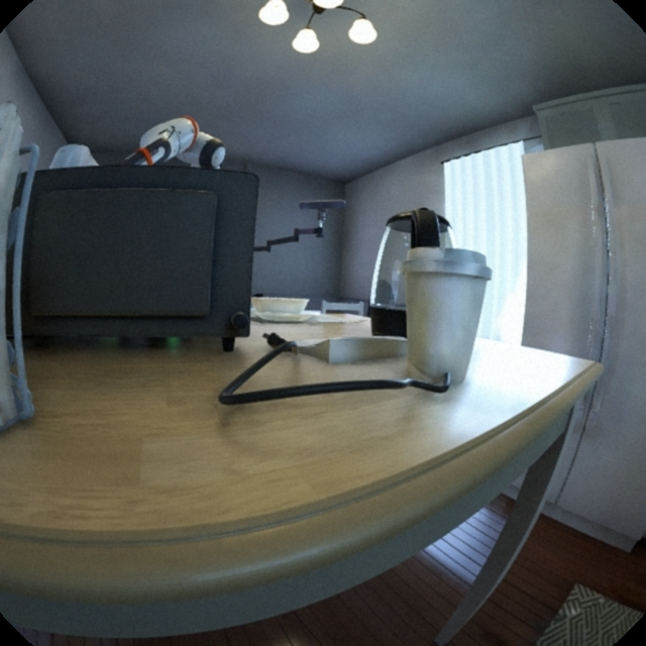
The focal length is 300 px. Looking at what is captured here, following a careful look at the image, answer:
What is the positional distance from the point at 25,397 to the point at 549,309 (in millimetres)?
1522

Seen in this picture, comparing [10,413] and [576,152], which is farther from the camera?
[576,152]

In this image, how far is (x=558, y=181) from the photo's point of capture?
3.130ft

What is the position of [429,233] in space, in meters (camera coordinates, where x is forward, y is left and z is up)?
(0.360, -0.138, 0.116)

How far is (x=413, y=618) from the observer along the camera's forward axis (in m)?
0.587

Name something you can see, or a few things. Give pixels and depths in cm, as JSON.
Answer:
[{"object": "white paper towel", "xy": [337, 352], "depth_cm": 31.8}, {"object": "white lidded paper cup", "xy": [454, 323], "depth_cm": 23.7}, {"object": "dark grey toaster oven", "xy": [112, 219], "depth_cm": 23.2}, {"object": "white plate", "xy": [282, 317], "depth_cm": 63.2}]

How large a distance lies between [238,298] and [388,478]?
0.248 m

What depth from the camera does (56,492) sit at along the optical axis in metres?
0.068

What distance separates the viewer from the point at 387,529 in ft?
0.304

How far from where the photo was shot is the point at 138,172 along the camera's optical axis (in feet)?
0.810

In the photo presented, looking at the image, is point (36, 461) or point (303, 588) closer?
point (36, 461)

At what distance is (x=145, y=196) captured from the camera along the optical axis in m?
0.243

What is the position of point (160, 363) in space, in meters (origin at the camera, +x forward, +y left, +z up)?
(0.260, 0.157, -0.040)

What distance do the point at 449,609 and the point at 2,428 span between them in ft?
3.886

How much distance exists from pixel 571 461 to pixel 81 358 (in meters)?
1.620

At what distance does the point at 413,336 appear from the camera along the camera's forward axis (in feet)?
0.864

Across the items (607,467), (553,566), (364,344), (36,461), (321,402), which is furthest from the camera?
(607,467)

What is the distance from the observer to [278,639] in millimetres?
514
